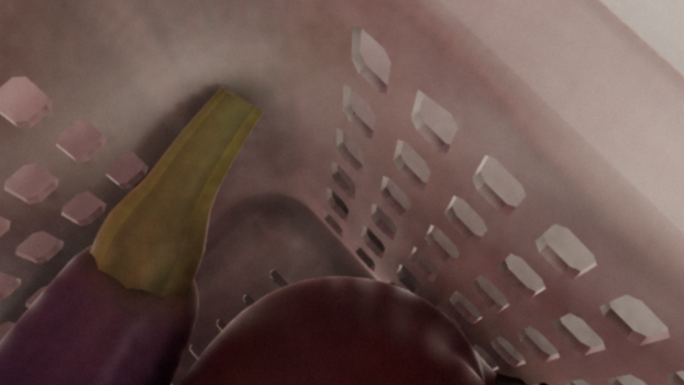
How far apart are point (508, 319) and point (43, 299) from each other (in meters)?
0.076

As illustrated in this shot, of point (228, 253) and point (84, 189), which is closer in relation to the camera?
point (84, 189)

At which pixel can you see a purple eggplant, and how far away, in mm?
[129, 320], 103 mm

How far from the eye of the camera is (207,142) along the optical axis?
0.344 ft

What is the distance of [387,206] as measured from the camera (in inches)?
4.17

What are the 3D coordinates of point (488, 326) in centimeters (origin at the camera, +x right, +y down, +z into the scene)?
(2.5, 2.3, 10.7)

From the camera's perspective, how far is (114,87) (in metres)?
0.102

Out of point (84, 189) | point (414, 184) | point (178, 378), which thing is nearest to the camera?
point (414, 184)

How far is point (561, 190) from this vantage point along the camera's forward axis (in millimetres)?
62

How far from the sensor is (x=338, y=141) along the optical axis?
0.343 ft

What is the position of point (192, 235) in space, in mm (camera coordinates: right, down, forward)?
(-25, 7, 107)

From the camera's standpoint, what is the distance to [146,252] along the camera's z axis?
4.06 inches

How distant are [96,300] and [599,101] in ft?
0.269

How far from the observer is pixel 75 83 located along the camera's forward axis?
0.097m

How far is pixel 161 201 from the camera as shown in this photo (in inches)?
4.10

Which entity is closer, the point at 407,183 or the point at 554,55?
the point at 554,55

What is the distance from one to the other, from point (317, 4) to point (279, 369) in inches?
2.10
